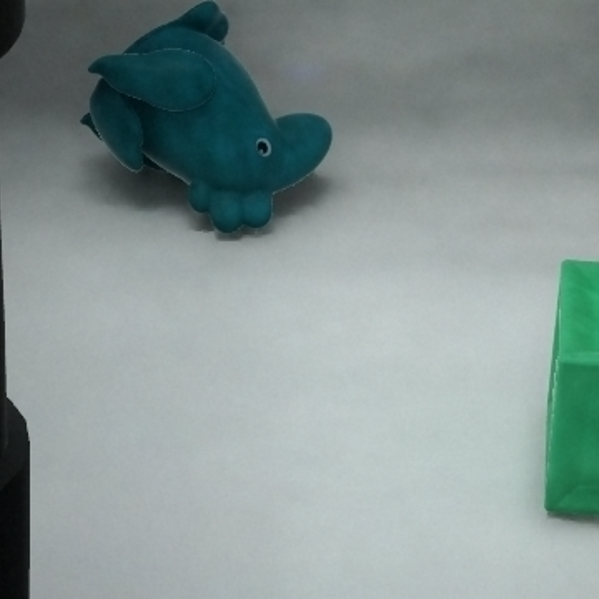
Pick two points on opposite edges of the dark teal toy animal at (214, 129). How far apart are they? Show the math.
Real size ≈ 6.9 cm
Edges: (130, 45), (277, 192)
Apparent size = √((277 - 130)² + (192 - 45)²) = 208 px
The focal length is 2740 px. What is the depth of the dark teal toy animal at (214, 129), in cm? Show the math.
Distance from the camera = focal length × real size / apparent size = 2740 × 6.9 / 208 = 90.9 cm
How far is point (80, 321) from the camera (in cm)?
85.6
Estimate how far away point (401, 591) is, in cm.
75.5
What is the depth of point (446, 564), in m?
0.77
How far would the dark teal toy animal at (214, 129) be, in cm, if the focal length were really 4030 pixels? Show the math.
Distance from the camera = focal length × real size / apparent size = 4030 × 6.9 / 208 = 133.7 cm
